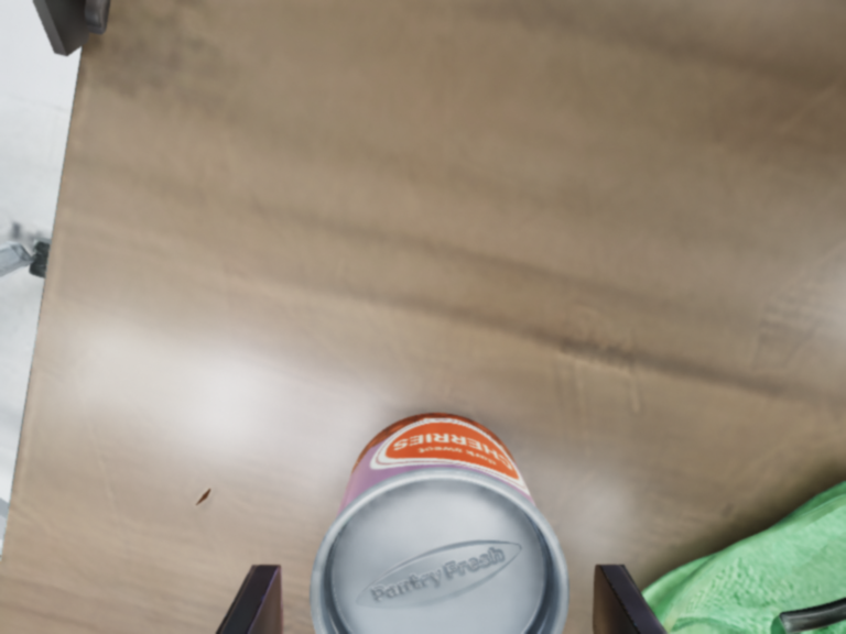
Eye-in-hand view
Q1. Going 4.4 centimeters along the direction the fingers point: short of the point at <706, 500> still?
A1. No

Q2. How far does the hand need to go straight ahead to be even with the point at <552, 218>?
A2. About 3.2 centimeters

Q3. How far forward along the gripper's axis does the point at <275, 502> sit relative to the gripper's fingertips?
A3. About 3.3 centimeters

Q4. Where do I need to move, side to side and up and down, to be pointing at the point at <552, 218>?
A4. 3.9 centimeters to the right; 10.5 centimeters up

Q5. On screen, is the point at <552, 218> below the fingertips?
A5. No

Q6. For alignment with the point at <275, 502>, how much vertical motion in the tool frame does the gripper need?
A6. 0.5 centimeters up

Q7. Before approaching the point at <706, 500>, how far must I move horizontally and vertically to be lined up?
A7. 9.6 centimeters to the right; 0.7 centimeters up

